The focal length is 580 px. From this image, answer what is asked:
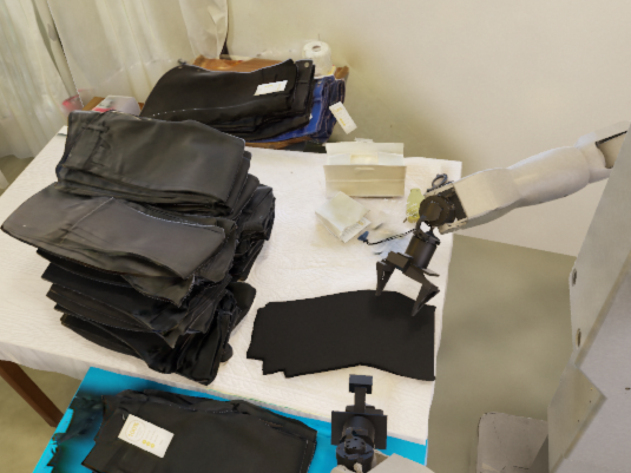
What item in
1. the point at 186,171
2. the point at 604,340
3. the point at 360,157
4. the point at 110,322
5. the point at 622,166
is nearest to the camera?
the point at 622,166

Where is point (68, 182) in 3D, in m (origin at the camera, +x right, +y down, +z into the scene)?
(-0.583, -0.129, 1.356)

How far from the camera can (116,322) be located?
127.7 centimetres

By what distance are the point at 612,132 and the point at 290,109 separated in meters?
0.93

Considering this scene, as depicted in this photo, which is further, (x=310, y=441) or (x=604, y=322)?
(x=310, y=441)

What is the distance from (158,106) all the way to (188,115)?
0.482 feet

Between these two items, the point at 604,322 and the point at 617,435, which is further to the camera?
the point at 617,435

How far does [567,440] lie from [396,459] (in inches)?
16.14

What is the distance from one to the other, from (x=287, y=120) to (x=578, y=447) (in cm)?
122.1

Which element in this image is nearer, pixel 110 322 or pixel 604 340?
pixel 604 340

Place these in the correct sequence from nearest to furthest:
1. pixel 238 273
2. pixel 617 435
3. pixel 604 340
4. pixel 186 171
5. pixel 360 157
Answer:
pixel 604 340 < pixel 617 435 < pixel 186 171 < pixel 238 273 < pixel 360 157

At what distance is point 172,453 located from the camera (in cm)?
121.7

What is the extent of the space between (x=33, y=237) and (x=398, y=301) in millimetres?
840

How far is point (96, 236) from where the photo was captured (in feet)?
4.04

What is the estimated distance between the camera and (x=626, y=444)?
1027mm

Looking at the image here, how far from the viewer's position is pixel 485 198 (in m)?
1.18

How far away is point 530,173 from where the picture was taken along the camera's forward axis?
119.0 cm

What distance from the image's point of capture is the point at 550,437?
126.6cm

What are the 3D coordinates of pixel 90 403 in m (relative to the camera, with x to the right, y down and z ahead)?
(-0.525, 0.390, 1.338)

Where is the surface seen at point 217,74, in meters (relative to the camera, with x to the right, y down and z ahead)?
(-0.343, -0.565, 2.007)

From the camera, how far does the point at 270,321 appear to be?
139.8 centimetres

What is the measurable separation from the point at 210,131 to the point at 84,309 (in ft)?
1.68

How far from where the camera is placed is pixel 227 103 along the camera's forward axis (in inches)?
74.40
